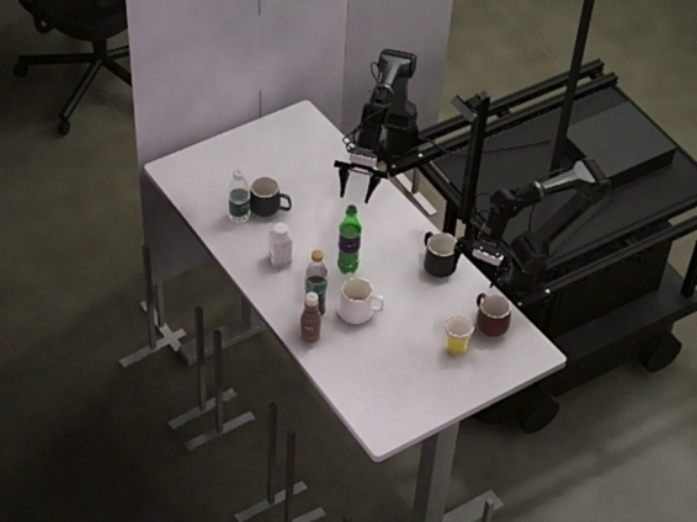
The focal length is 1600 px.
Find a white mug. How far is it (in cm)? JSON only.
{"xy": [361, 293], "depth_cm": 427.4}
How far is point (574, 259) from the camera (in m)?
4.489
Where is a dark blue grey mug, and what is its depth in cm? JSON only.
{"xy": [261, 197], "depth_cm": 441.7}
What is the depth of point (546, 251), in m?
4.232
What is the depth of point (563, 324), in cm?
489.5
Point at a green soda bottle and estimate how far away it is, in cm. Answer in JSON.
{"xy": [347, 236], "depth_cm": 422.4}
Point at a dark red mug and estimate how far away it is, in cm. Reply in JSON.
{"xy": [490, 324], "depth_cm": 417.0}
